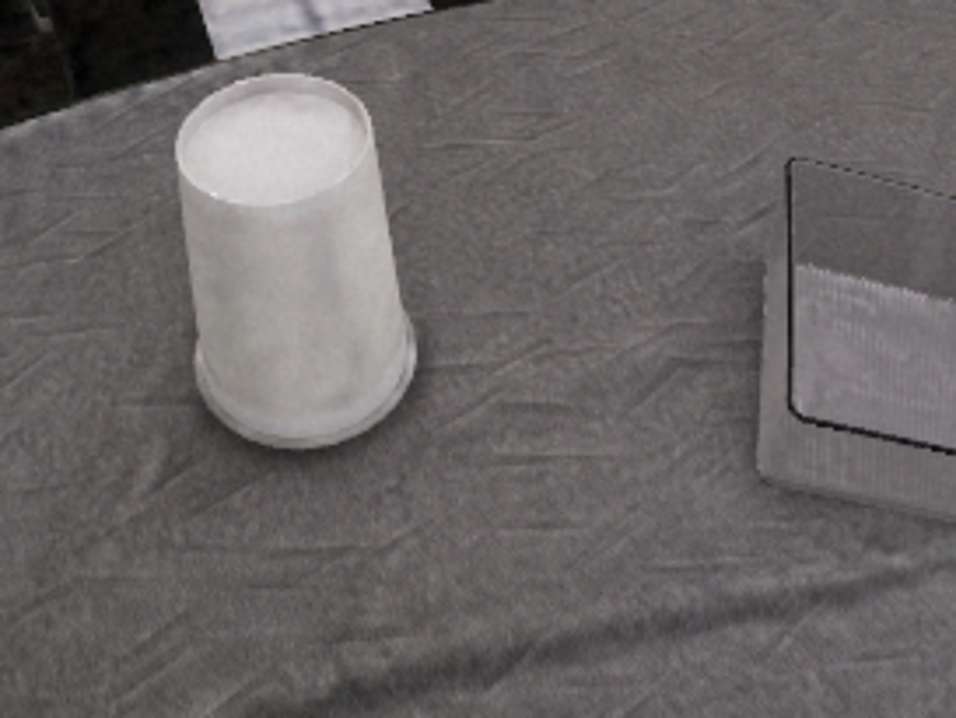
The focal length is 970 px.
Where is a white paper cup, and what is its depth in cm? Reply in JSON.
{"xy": [302, 194], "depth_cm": 27.8}
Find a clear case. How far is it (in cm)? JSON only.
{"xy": [894, 401], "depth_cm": 36.9}
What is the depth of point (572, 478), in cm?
35.7
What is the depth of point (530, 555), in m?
0.34
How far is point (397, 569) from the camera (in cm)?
33.7
